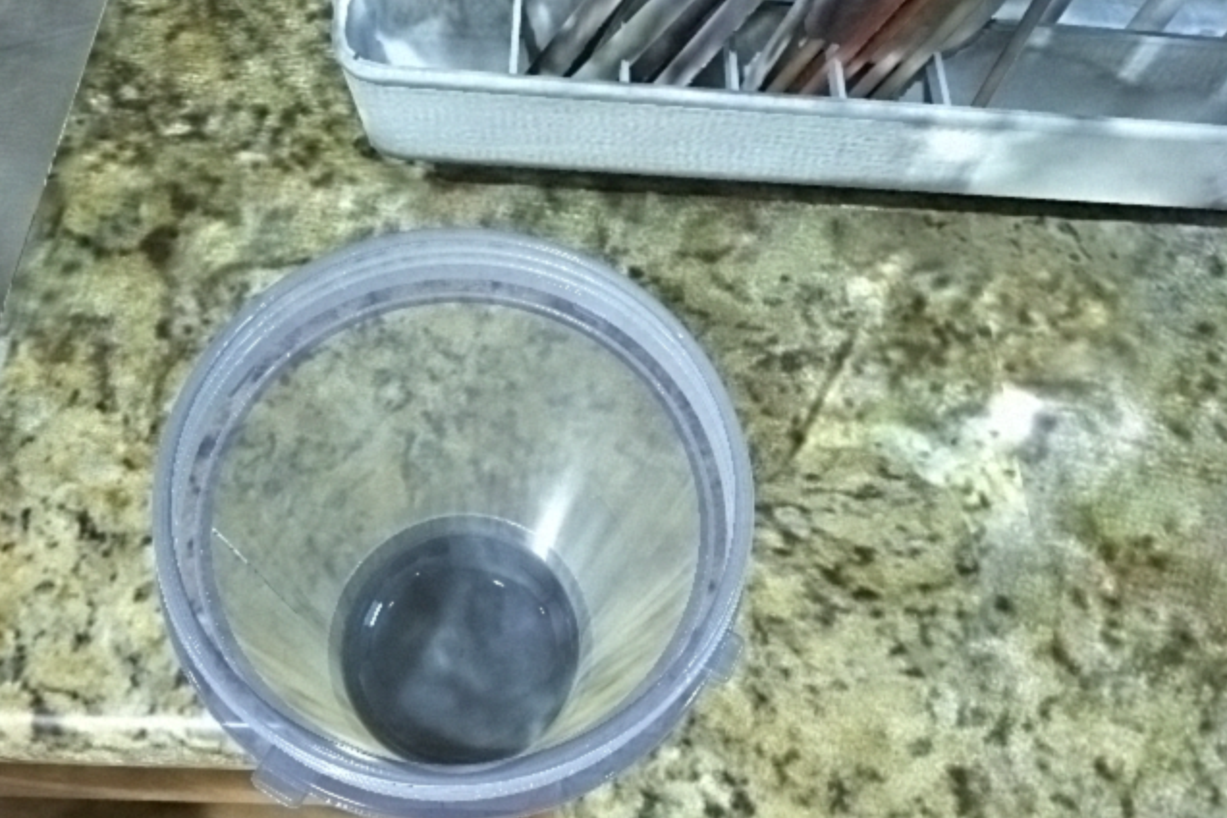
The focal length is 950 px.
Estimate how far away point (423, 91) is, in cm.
28.3
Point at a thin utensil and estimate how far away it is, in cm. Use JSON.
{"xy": [1015, 47], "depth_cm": 31.1}
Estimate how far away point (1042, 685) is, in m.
0.312
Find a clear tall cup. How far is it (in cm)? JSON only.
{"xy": [429, 606], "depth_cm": 29.6}
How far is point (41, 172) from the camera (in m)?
0.546
